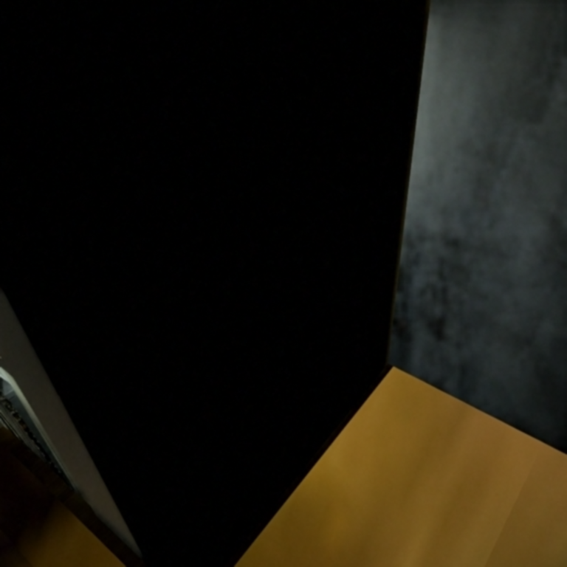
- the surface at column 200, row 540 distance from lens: 2.3 m
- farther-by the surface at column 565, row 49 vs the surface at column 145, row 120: 0.7 m
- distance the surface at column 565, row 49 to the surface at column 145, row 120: 1.5 m
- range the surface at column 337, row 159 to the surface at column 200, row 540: 1.7 m
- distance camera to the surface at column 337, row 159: 2.0 m
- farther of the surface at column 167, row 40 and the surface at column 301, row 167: The surface at column 301, row 167
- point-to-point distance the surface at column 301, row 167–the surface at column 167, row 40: 0.7 m
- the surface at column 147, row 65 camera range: 1.2 m
